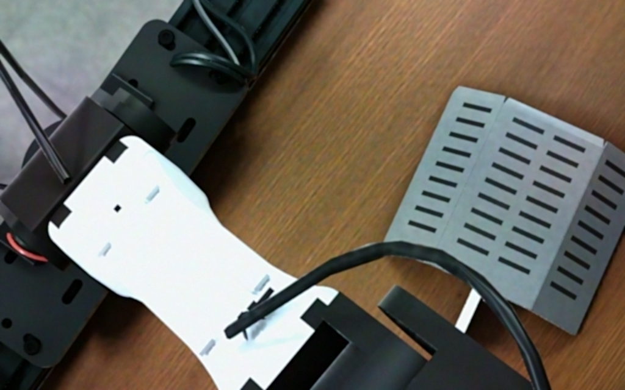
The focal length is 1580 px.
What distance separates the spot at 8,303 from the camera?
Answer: 881 mm
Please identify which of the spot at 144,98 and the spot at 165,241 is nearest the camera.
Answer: The spot at 165,241
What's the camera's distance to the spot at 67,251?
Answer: 727 mm
